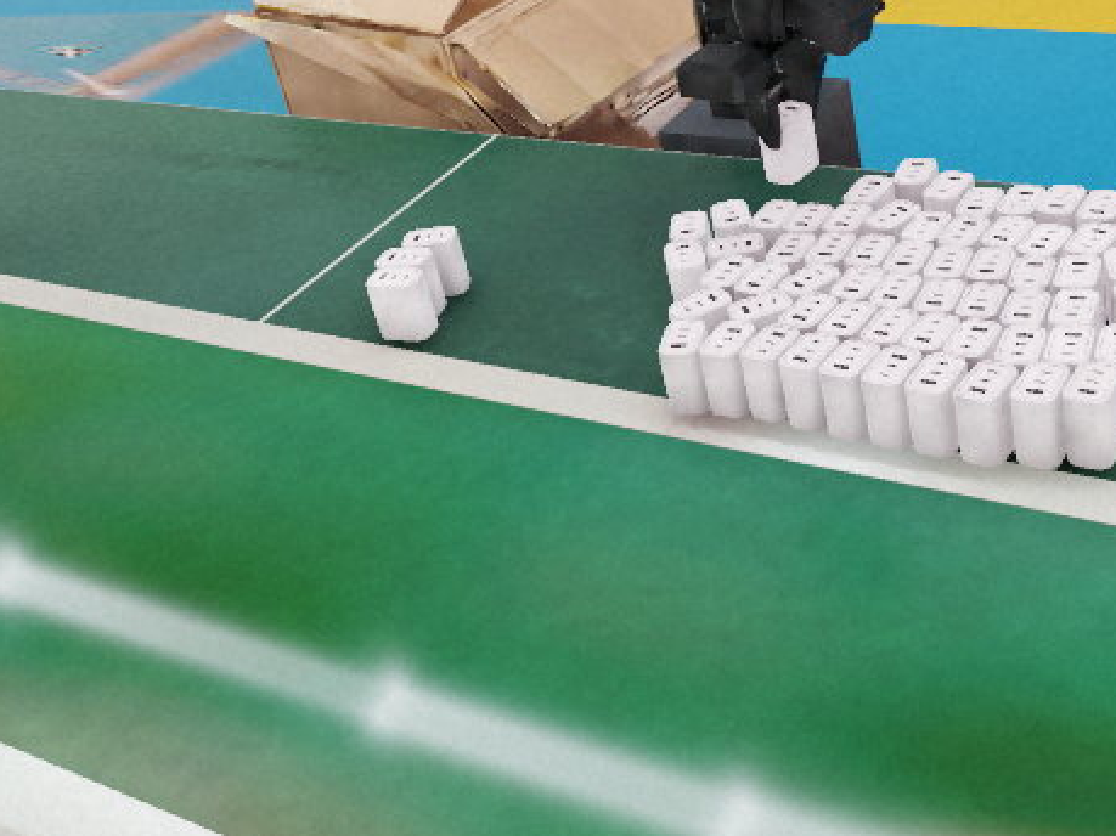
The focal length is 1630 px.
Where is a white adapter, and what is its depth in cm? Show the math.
Location: (922, 399)
Opposite edges: (928, 454), (938, 352)
Size in the image = √((938 - 928)² + (454 - 352)²) = 102 px
Physical size ≈ 6.6 cm
Depth = focal length × physical size / size in the image = 1630 × 6.6 / 102 = 105.5 cm
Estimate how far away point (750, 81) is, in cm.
118.2
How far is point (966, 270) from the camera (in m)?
1.157
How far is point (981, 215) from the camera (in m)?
1.216
